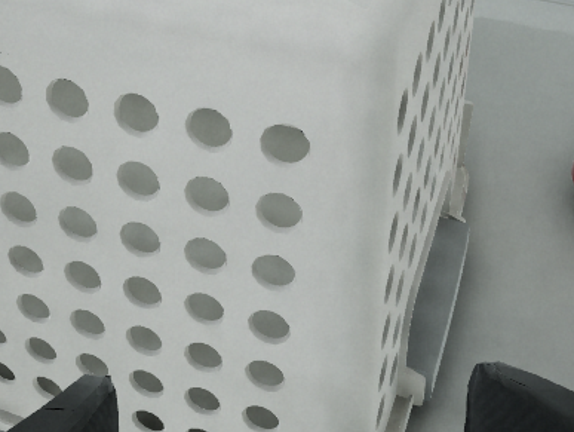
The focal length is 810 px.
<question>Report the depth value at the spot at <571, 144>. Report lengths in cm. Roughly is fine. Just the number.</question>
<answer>36</answer>
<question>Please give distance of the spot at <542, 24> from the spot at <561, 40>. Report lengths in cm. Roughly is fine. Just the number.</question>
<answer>2</answer>
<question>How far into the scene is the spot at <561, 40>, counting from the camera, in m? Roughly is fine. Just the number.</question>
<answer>0.43</answer>
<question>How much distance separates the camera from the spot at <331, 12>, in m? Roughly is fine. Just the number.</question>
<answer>0.14</answer>
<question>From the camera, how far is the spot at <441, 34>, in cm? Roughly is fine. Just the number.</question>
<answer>20</answer>
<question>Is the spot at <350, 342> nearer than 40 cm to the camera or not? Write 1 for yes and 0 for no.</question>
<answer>1</answer>
